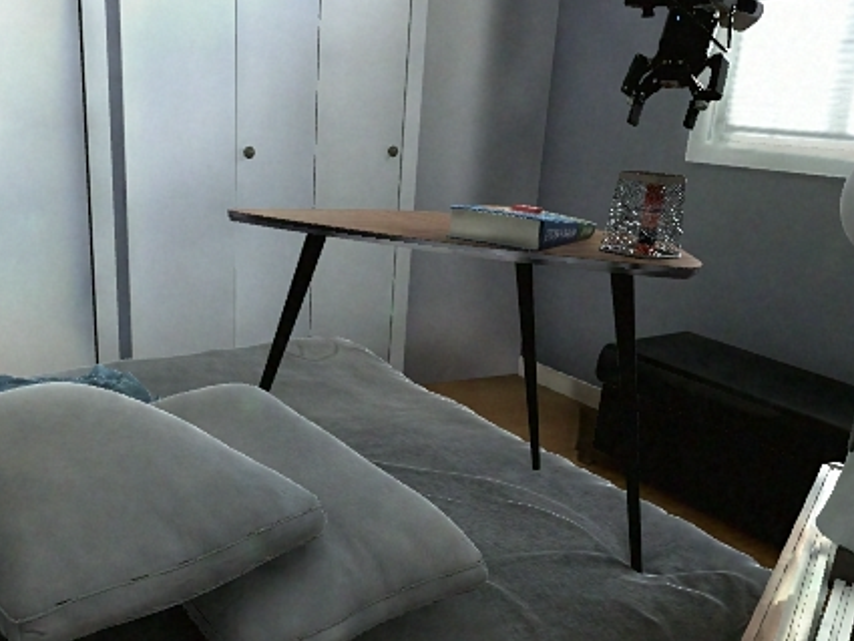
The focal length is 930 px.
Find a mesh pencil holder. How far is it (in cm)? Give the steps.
Location: (646, 177)
Edge pixels: (639, 258), (646, 170)
Span in pixels = √((646 − 639)² + (258 − 170)²) = 88 px
Real span ≈ 13.0 cm
Depth = focal length × real span ÷ span in pixels = 930 × 13.0 ÷ 88 = 137.4 cm
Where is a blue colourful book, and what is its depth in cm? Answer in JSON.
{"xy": [509, 224], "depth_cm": 142.3}
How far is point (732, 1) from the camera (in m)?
1.334
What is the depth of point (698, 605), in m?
1.387
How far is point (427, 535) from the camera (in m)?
1.194
